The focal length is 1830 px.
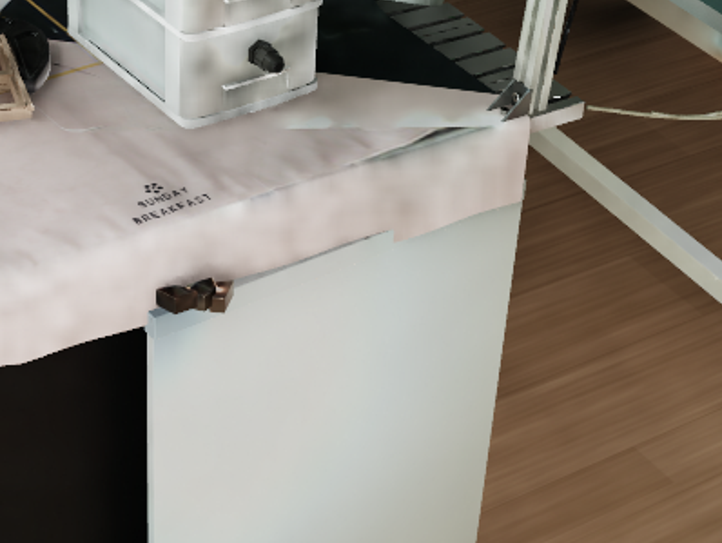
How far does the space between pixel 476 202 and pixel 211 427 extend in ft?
1.192

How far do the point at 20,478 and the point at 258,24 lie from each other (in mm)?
511

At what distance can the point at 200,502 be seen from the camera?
6.274ft

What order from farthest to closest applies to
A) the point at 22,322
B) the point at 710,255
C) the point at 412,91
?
the point at 710,255, the point at 412,91, the point at 22,322

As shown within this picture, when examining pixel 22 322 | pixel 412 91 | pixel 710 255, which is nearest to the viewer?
pixel 22 322

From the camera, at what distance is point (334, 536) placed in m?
2.091

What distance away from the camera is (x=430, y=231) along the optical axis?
1.914m

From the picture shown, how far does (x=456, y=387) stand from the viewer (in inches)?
82.24

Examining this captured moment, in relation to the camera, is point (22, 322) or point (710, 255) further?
point (710, 255)

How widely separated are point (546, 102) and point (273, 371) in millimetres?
403

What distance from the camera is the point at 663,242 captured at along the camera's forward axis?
9.189ft

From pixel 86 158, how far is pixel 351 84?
309 millimetres

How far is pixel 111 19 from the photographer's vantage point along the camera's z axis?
190.5cm

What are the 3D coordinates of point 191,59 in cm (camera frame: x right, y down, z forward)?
(-16.5, -20.8, 180.1)

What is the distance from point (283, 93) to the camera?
74.57 inches

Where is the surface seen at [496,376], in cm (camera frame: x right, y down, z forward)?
(15.7, 12.3, 212.7)

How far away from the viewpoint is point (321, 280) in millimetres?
1851

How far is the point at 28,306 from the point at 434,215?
45.9 cm

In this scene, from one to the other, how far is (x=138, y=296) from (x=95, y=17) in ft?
1.203

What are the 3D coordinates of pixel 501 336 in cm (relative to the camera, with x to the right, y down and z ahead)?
(16.1, 7.5, 209.3)

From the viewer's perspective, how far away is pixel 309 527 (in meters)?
2.052
